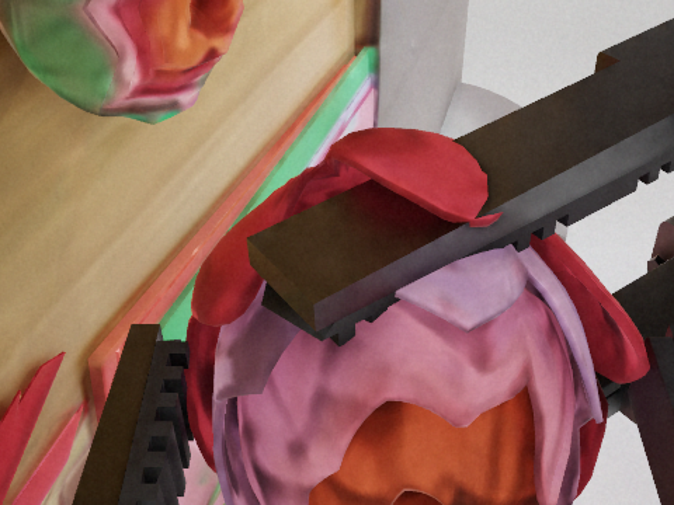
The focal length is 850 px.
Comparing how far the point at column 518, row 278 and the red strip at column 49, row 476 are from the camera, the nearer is the point at column 518, row 278.
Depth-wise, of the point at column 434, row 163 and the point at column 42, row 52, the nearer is the point at column 434, row 163.
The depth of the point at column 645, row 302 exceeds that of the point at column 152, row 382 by 0.048m.
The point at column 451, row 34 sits 0.707m from the camera.
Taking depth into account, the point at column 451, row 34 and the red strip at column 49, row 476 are 0.560m apart.
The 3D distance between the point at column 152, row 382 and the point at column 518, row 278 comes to 0.044m.
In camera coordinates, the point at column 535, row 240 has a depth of 0.114m.
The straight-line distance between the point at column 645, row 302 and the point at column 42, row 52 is 0.122m.
